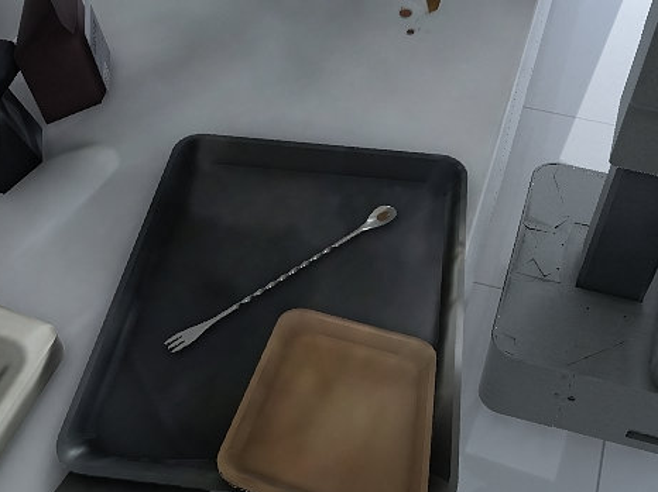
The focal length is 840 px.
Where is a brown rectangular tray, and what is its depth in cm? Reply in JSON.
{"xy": [350, 422], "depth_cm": 67.7}
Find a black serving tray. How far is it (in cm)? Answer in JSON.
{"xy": [240, 233], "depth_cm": 82.1}
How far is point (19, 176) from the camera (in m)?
0.857
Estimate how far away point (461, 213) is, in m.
0.819
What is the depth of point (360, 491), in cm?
64.3
